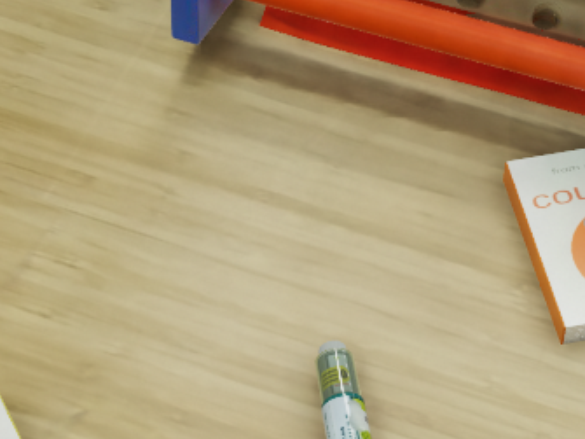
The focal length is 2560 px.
Prompt: How far from the camera would you say the surface at (351, 205) is? (in cm)
Response: 121.7

Prompt: Distance of the surface at (381, 142) relative to the green marker @ (334, 364)? (in cm)
Response: 14.8

Prompt: What's the camera depth reading for the surface at (289, 299)? (in cm)
Response: 118.2

Prompt: Tell me the distance from the viewpoint to the surface at (138, 340). (in cm)
Response: 116.6

Prompt: Compute the depth of the green marker @ (334, 364) in camera coordinates. (in cm)
Response: 113.6

Prompt: What distance separates the surface at (393, 198) from the camera? (in cm)
Response: 122.0

Prompt: Please report the distance between the lens and the surface at (210, 410). (in cm)
Response: 114.3

